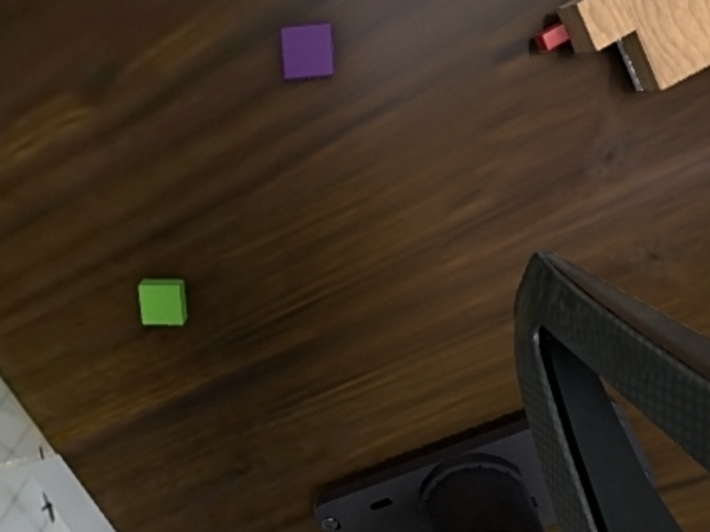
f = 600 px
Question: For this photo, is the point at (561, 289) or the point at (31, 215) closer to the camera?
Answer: the point at (561, 289)

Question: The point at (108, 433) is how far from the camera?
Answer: about 415 millimeters

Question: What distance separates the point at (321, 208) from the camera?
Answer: about 361 millimeters

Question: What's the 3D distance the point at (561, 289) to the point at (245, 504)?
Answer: about 396 millimeters

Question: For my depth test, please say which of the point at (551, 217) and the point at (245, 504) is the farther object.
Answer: the point at (245, 504)

